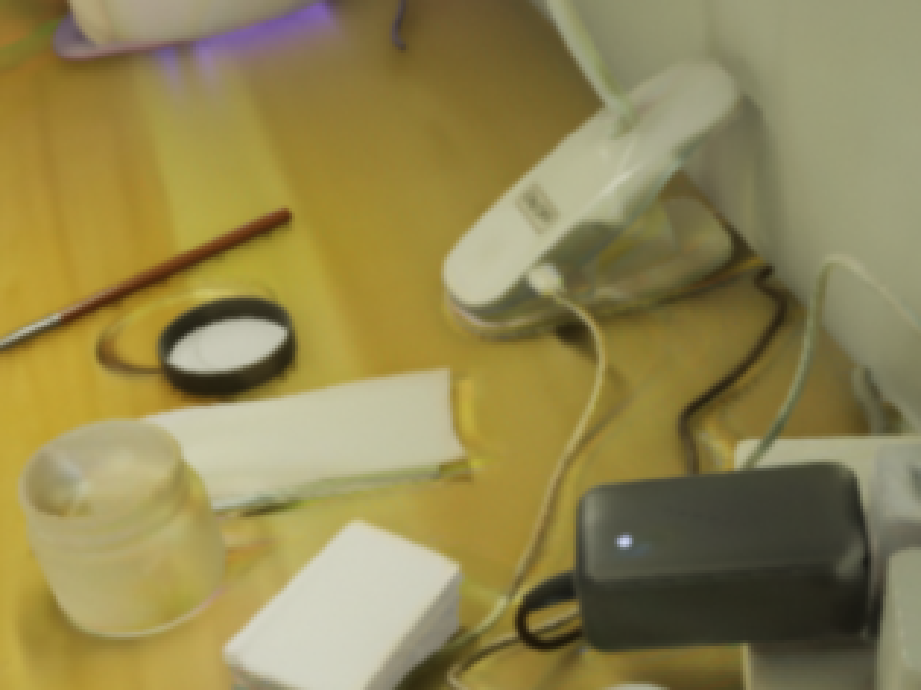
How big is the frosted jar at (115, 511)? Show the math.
True size ≈ 6.6 cm
Opposite edges: (76, 429), (168, 622)
Size in pixels = √((168 - 76)² + (622 - 429)²) = 214 px
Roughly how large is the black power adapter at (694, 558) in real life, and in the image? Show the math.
True size ≈ 7.0 cm
Opposite edges: (573, 565), (870, 548)
Size in pixels = √((870 - 573)² + (565 - 548)²) = 297 px
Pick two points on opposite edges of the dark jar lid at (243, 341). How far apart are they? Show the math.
True size ≈ 5.3 cm
Opposite edges: (161, 363), (294, 329)
Size in pixels = √((294 - 161)² + (363 - 329)²) = 137 px
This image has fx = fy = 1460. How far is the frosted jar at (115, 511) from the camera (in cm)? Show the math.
Distance from the camera = focal length × true size / size in pixels = 1460 × 6.6 / 214 = 45.0 cm
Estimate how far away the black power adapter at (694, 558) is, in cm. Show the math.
Distance from the camera = focal length × true size / size in pixels = 1460 × 7.0 / 297 = 34.4 cm
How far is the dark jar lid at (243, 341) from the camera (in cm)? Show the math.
Distance from the camera = focal length × true size / size in pixels = 1460 × 5.3 / 137 = 56.5 cm
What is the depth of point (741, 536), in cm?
35.3
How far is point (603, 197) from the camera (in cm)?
51.2
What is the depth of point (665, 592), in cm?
35.1
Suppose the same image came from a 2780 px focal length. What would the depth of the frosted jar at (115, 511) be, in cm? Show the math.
Distance from the camera = focal length × true size / size in pixels = 2780 × 6.6 / 214 = 85.7 cm
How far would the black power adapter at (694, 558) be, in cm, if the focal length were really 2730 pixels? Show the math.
Distance from the camera = focal length × true size / size in pixels = 2730 × 7.0 / 297 = 64.3 cm
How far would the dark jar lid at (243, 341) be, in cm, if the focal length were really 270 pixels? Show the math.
Distance from the camera = focal length × true size / size in pixels = 270 × 5.3 / 137 = 10.4 cm
